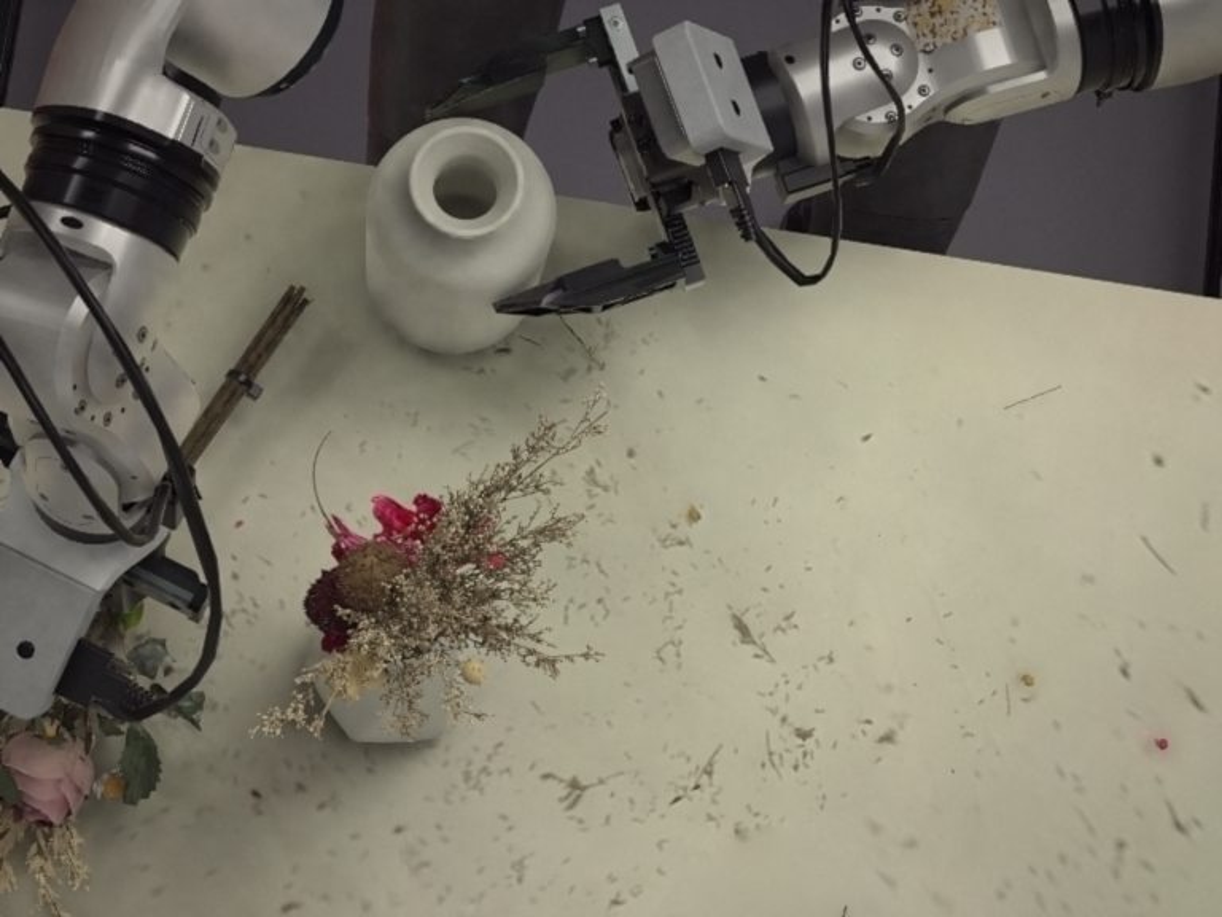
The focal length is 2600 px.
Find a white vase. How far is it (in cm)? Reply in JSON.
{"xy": [479, 185], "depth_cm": 113.0}
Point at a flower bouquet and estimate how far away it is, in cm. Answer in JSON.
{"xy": [341, 604], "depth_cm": 92.0}
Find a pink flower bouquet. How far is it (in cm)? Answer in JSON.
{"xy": [32, 758], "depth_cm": 104.8}
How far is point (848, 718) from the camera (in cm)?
113.0
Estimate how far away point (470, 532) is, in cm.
88.9
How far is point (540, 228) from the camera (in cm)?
104.3
